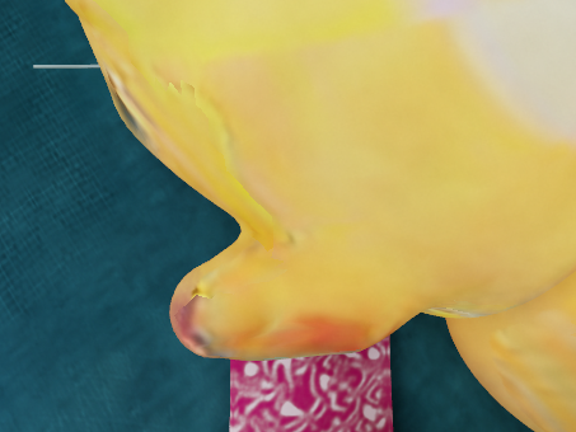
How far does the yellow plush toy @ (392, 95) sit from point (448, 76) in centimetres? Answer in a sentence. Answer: The Euclidean distance from point (448, 76) to the yellow plush toy @ (392, 95) measures 1.0 centimetres.
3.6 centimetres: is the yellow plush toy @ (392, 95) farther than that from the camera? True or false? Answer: true
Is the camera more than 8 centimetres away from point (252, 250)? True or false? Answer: true
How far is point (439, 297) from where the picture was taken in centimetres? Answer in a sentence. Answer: From the viewpoint of this photo, point (439, 297) is 10.5 centimetres away.
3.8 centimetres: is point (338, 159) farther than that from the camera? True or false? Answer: true
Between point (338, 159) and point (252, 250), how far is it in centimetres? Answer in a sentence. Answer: A straight line from point (252, 250) to point (338, 159) would be 3.3 centimetres long.
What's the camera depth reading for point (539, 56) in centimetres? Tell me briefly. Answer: Point (539, 56) appears at a camera distance of 7.6 centimetres.
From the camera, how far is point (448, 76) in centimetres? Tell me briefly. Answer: By my estimate, point (448, 76) is 7.6 centimetres from the camera.
